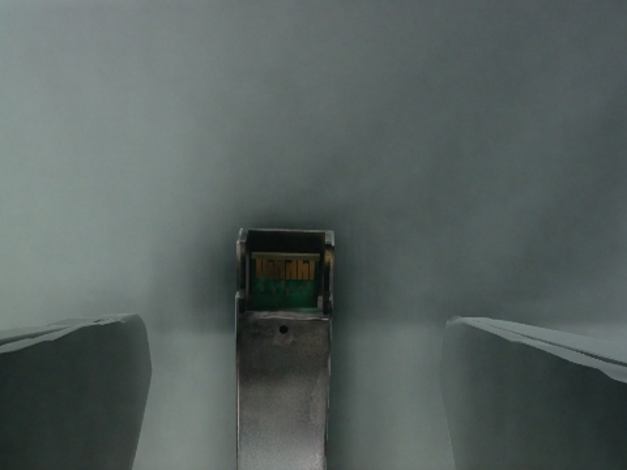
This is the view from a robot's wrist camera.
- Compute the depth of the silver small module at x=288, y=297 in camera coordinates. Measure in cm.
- 11.3 cm or so.
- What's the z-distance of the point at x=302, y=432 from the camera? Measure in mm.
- The depth is 117 mm.
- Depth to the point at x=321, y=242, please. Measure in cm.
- That's 11.5 cm.
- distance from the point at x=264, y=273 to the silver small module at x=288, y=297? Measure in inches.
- Approximately 0.2 in.
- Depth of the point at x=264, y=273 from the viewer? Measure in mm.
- Somewhere near 112 mm.
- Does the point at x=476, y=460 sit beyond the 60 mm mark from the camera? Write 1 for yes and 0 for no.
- 1
